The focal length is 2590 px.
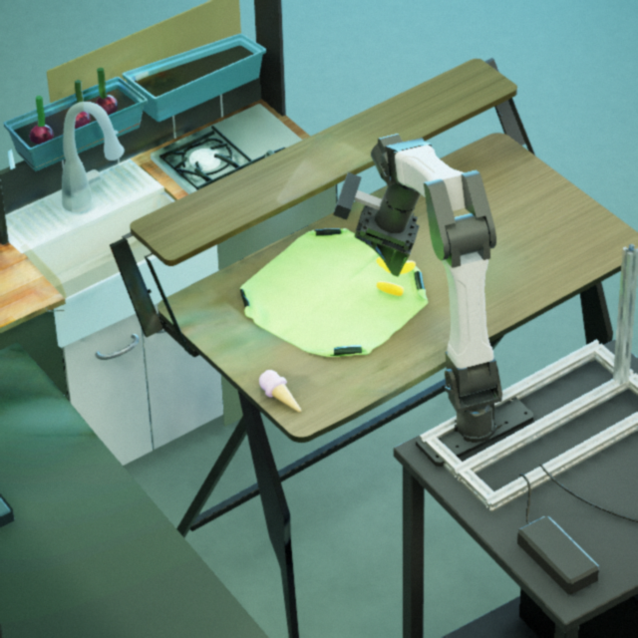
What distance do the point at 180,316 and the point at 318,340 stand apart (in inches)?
9.78

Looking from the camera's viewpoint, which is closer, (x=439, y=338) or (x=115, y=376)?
(x=439, y=338)

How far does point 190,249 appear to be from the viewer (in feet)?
14.53

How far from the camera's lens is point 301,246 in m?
4.62

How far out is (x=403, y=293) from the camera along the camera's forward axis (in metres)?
4.52

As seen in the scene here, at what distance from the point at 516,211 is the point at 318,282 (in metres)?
0.40

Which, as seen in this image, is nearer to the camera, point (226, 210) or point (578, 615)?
point (578, 615)

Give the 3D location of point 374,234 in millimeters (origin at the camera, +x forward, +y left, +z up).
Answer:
(4404, -94, 143)

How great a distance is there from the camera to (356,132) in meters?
4.66

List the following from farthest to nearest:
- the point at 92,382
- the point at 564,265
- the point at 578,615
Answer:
the point at 92,382 → the point at 564,265 → the point at 578,615

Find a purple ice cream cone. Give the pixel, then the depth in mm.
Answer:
[273, 383], 4308 mm

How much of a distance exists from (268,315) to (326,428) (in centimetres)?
29.2

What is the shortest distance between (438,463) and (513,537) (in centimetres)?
19.7

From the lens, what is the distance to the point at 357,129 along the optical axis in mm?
4666

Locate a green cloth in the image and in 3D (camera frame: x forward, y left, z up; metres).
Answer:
(310, 302), at (4.508, 0.015, 0.029)

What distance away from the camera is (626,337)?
14.079 ft

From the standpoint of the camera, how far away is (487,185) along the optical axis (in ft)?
15.54

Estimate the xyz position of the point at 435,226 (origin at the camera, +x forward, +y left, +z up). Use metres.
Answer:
(4.095, -0.184, 0.146)

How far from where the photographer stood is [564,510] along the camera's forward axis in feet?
13.72
